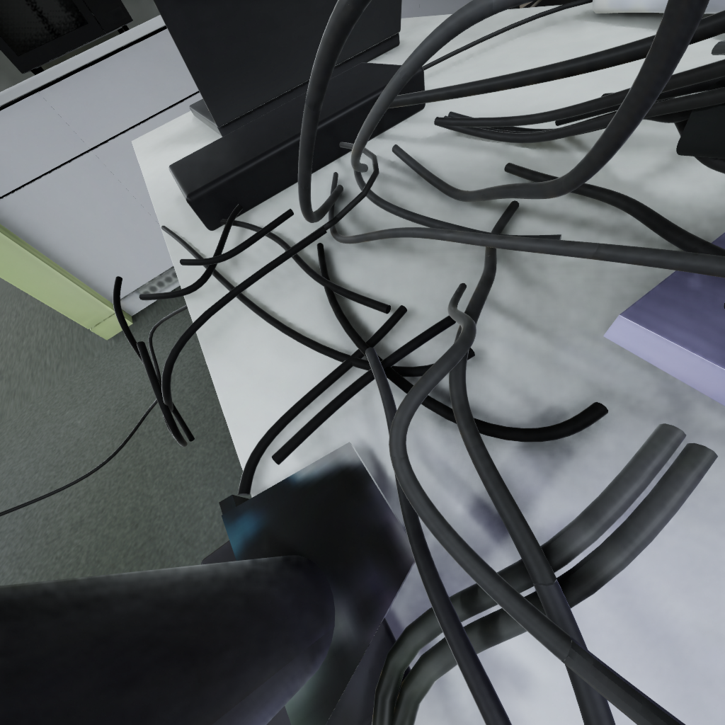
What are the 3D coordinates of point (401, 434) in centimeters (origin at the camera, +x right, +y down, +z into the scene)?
(0.9, 1.6, 6.2)

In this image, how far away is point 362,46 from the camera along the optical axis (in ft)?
1.463

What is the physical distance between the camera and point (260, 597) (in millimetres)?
64

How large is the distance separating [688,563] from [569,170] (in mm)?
227

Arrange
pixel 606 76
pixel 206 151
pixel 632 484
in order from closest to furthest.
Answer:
pixel 632 484 → pixel 606 76 → pixel 206 151

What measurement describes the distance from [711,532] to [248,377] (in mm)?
196

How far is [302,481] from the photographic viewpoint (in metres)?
0.121

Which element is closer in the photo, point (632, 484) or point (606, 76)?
point (632, 484)

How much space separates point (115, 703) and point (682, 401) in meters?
0.168

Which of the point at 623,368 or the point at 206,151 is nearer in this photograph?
the point at 623,368

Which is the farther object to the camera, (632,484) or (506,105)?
(506,105)

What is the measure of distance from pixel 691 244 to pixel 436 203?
14.6 cm

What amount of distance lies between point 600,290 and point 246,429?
0.192 meters

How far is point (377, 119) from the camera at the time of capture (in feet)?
0.483

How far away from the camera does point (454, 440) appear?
11.9 centimetres

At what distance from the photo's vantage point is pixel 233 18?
344mm

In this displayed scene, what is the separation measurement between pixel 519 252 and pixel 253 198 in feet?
0.810

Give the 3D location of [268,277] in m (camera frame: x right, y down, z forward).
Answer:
(-0.071, -0.064, 0.215)

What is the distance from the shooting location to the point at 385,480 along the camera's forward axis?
0.118 metres

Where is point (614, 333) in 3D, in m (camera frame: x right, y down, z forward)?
(0.109, -0.012, 0.122)

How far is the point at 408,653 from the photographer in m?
0.081

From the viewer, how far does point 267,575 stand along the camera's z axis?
0.242 feet

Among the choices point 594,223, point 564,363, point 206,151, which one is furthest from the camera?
point 206,151
